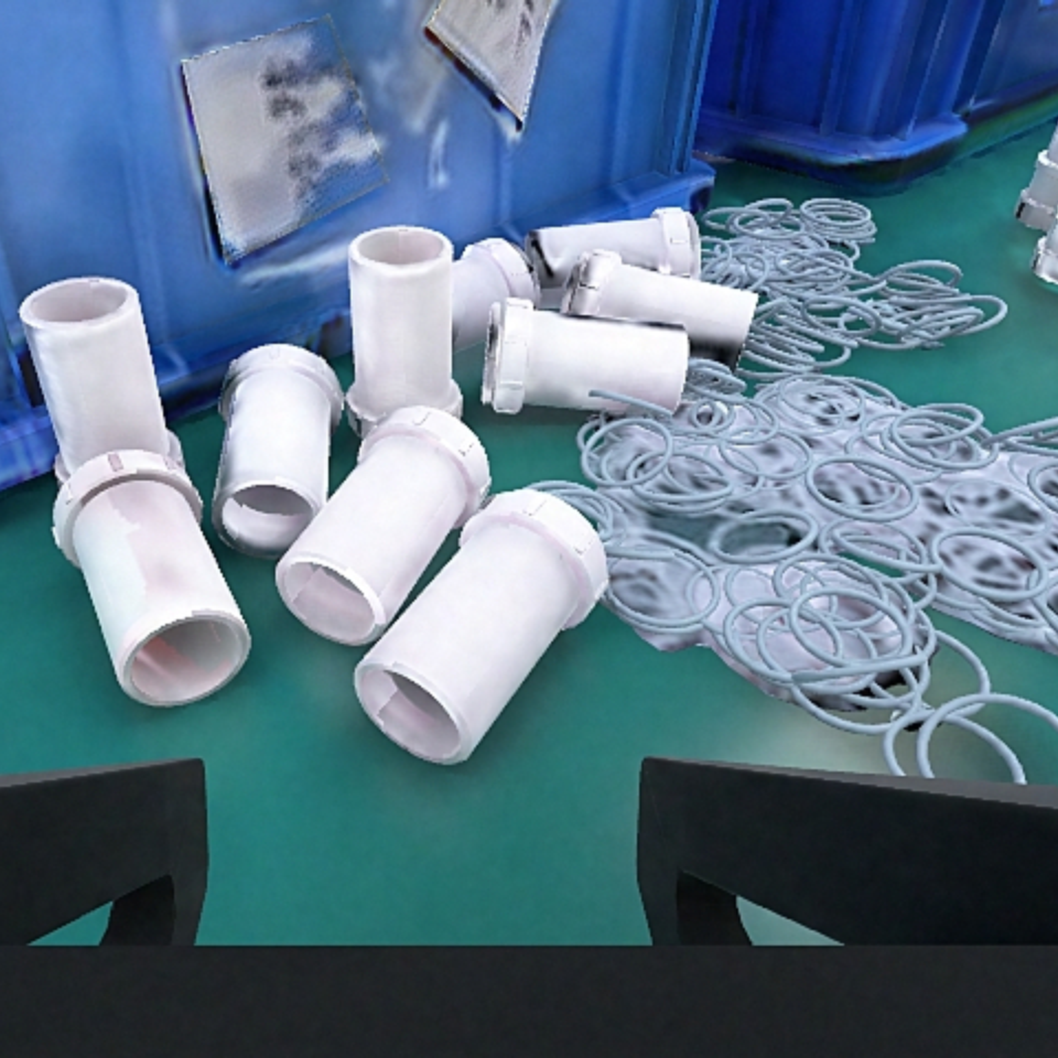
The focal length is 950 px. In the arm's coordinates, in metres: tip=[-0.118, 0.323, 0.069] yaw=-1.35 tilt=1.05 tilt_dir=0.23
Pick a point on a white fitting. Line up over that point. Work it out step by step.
White fitting: pixel (527, 580)
Where the gripper would land: (425, 1024)
Gap right in the image ≈ 0.020 m
Gap up in the image ≈ 0.066 m
Image right, in the arm's axes = (cos(yaw), sin(yaw)) = (cos(-1.35), sin(-1.35)) = (0.219, -0.976)
Image up, in the arm's axes = (-sin(yaw), cos(yaw)) = (0.976, 0.219)
Move = gap right × image right + gap up × image up = 0.020 × (0.219, -0.976) + 0.066 × (0.976, 0.219) = (0.069, -0.005) m
New position = tip + move = (-0.118, 0.323) + (0.069, -0.005) = (-0.049, 0.318) m
Distance to move = √(0.069² + (-0.005)²) = 0.069 m
Lined up before the move (within 0.02 m)? 0.069 ≥ 0.02, so no
